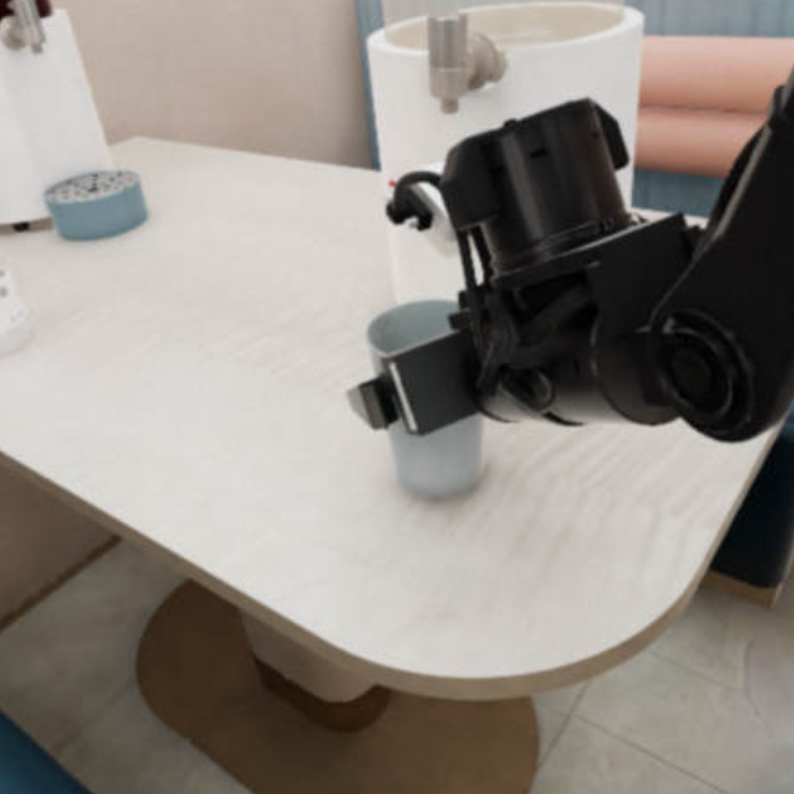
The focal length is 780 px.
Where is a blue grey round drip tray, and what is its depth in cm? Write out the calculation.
Pixel: (73, 217)
Edge pixels: (50, 215), (145, 200)
Apparent span = √((145 − 50)² + (215 − 200)²) = 96 px
Actual span ≈ 11.4 cm
Depth = focal length × actual span / apparent span = 780 × 11.4 / 96 = 92.6 cm
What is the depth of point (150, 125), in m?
1.389
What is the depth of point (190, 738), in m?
1.189
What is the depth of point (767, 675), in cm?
119.0
